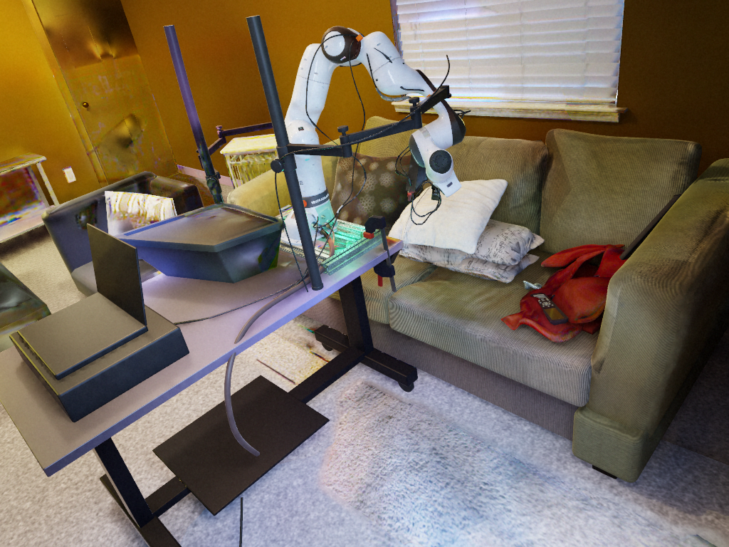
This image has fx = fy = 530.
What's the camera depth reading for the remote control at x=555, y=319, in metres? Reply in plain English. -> It's roughly 1.72 metres from the lens.
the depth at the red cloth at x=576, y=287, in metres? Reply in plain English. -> Looks like 1.74 metres.
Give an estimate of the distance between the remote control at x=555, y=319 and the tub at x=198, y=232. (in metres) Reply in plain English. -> Just about 1.20 metres.
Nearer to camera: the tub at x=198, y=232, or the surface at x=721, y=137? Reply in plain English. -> The tub at x=198, y=232, by the look of it.
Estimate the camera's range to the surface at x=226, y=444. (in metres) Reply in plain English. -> Roughly 1.92 metres from the viewpoint.
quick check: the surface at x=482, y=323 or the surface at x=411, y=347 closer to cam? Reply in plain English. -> The surface at x=482, y=323, I think.
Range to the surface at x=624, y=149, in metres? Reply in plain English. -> That's 1.92 metres.
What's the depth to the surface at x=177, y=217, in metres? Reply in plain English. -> Approximately 1.90 metres.
